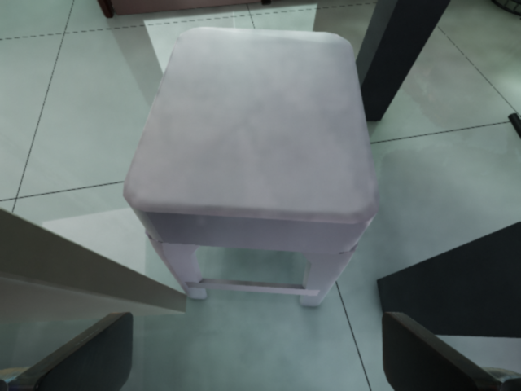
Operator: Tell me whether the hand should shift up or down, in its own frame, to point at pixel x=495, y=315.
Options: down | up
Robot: down
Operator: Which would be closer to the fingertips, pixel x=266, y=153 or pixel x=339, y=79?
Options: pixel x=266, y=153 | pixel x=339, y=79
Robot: pixel x=266, y=153
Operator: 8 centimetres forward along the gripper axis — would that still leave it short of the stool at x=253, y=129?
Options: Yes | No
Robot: Yes
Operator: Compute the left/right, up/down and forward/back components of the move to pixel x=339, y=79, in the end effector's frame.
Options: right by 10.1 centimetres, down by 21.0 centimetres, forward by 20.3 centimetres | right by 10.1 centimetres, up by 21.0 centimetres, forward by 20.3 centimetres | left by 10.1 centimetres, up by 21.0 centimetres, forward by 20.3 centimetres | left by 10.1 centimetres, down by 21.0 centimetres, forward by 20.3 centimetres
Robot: right by 10.1 centimetres, up by 21.0 centimetres, forward by 20.3 centimetres
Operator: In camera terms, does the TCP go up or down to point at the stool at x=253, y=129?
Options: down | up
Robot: up
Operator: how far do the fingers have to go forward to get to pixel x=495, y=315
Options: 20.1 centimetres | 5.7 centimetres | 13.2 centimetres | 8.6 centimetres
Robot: 20.1 centimetres
